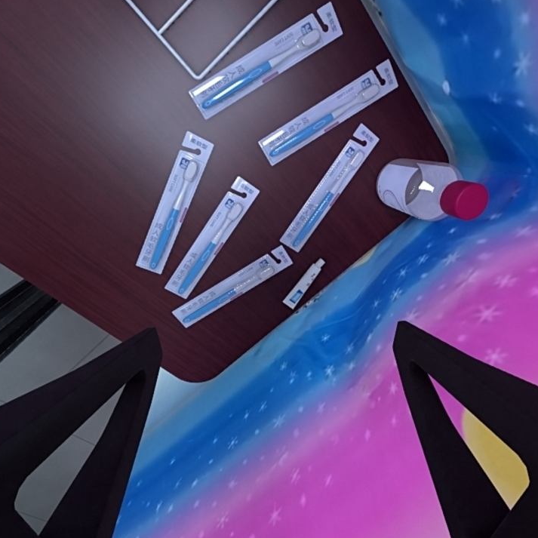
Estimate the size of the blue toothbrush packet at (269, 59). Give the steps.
Actual size ~ 22.4 cm
Edges: (197, 105), (337, 17)
Size in the image = sqrt((337 - 197)**2 + (105 - 17)**2) = 165 px
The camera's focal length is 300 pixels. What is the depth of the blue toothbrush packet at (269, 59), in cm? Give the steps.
Depth = focal length * actual size / size in the image = 300 * 22.4 / 165 = 40.7 cm
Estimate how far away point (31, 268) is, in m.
0.464
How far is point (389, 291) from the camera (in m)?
0.409
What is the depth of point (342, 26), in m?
0.420
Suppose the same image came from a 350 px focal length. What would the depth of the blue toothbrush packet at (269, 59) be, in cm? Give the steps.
Depth = focal length * actual size / size in the image = 350 * 22.4 / 165 = 47.5 cm
